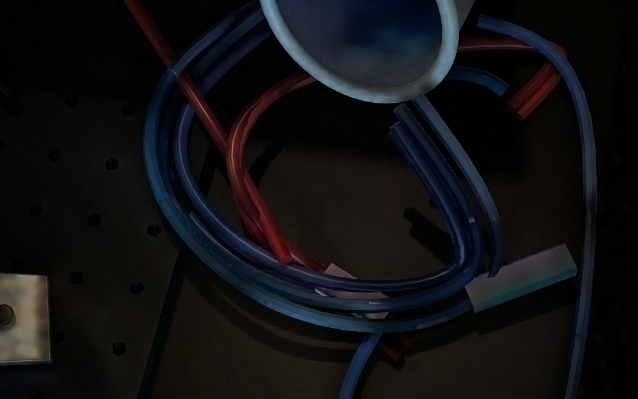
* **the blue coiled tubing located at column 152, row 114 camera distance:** 0.550 m
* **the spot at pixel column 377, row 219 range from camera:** 0.559 m
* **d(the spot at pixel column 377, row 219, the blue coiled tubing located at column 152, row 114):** 0.100 m
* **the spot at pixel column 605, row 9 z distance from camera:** 0.590 m
